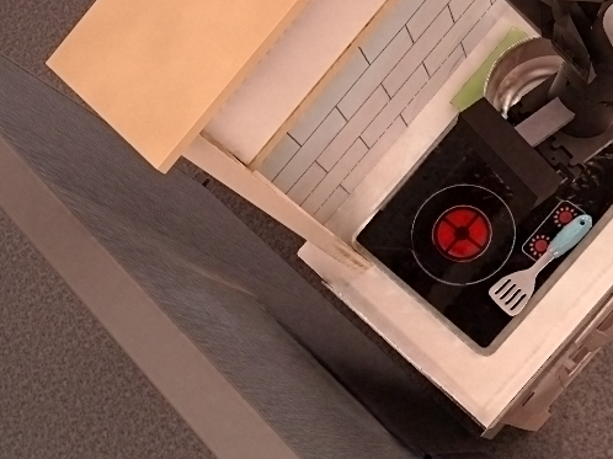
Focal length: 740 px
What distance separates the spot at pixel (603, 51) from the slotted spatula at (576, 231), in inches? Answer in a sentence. It's about 11.7 inches.
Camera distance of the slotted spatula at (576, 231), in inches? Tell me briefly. Approximately 28.3 inches.
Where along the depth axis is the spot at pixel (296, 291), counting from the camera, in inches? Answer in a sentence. It's about 49.7 inches away.
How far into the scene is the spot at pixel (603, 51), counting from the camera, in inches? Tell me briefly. Roughly 17.9 inches.
